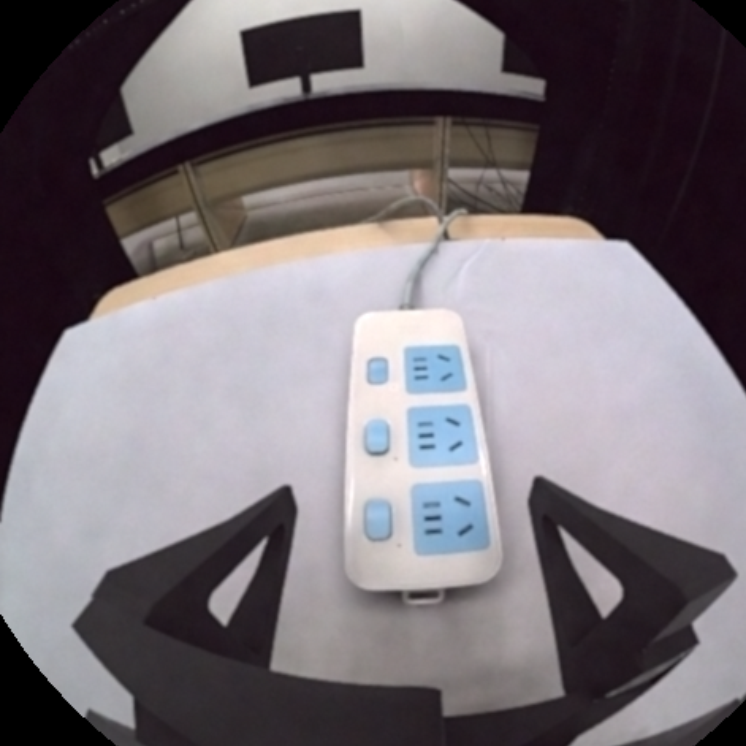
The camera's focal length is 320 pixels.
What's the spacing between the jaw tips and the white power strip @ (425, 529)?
around 33 millimeters

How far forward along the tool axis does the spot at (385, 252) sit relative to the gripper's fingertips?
around 249 millimeters

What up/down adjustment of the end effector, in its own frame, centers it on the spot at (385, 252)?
up 78 millimeters

